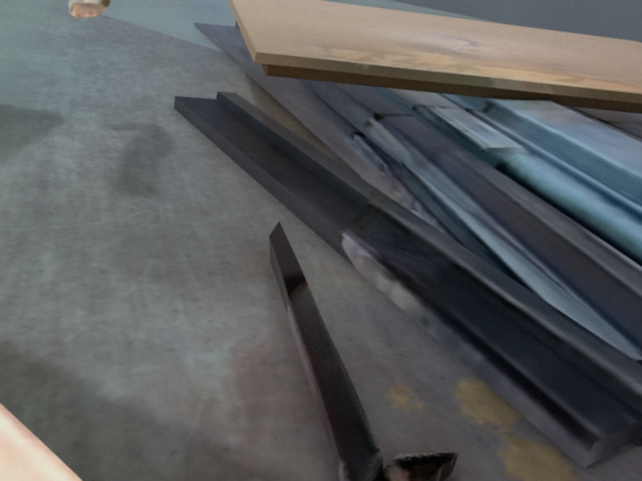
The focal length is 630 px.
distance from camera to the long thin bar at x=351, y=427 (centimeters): 31
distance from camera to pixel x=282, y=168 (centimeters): 64
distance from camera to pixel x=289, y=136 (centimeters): 71
